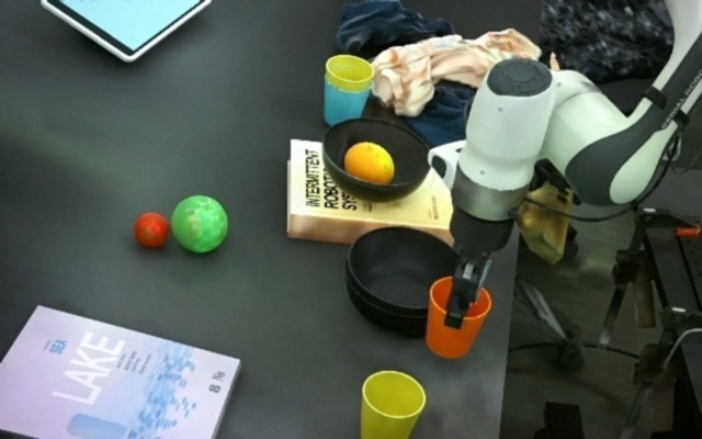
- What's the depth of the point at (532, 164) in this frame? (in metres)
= 1.52
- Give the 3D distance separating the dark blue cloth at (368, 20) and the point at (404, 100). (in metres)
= 0.27
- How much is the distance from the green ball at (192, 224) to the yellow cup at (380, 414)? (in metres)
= 0.42
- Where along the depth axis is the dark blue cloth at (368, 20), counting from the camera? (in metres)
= 2.43
